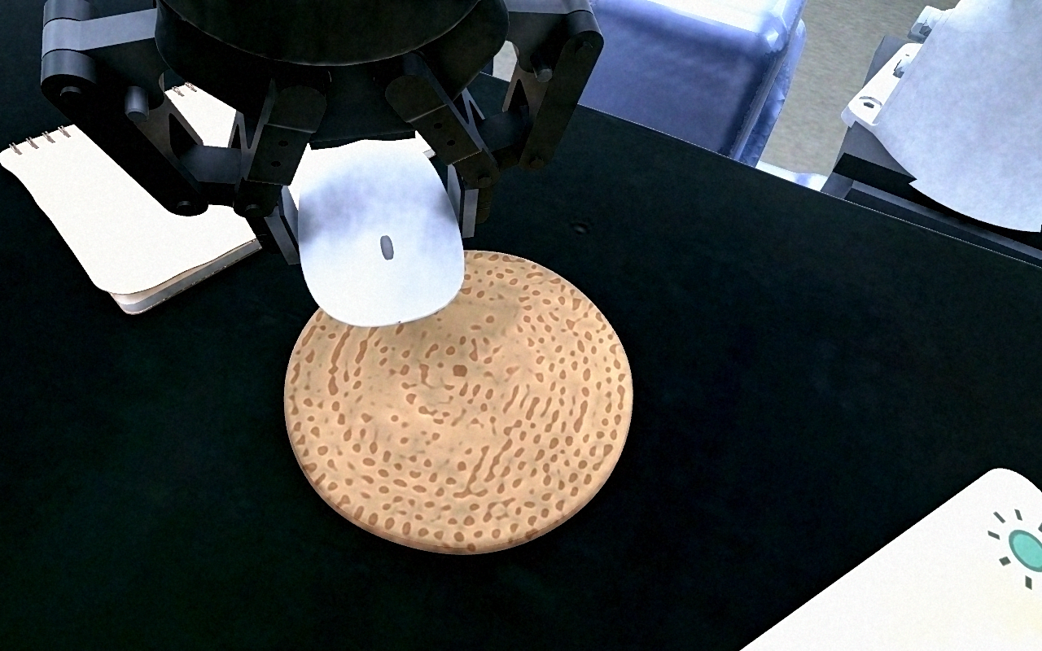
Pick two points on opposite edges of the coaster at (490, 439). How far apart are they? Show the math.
Physical size ≈ 15.1 cm
Edge pixels: (302, 472), (622, 346)
Size in the image = √((622 − 302)² + (472 − 346)²) = 344 px
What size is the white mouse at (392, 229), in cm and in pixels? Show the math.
Physical size ≈ 6.0 cm
Edge pixels: (298, 248), (455, 217)
Size in the image = √((455 − 298)² + (248 − 217)²) = 160 px
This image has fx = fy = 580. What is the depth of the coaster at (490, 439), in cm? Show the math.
Distance = focal length × physical size ÷ size in the image = 580 × 15.1 ÷ 344 = 25.5 cm
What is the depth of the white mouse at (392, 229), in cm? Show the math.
Distance = focal length × physical size ÷ size in the image = 580 × 6.0 ÷ 160 = 21.8 cm
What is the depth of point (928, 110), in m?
0.368
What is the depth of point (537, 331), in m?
0.280
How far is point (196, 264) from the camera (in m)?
0.285
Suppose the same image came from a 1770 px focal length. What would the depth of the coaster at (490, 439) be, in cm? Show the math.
Distance = focal length × physical size ÷ size in the image = 1770 × 15.1 ÷ 344 = 77.7 cm
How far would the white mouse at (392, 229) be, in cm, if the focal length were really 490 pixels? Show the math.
Distance = focal length × physical size ÷ size in the image = 490 × 6.0 ÷ 160 = 18.4 cm
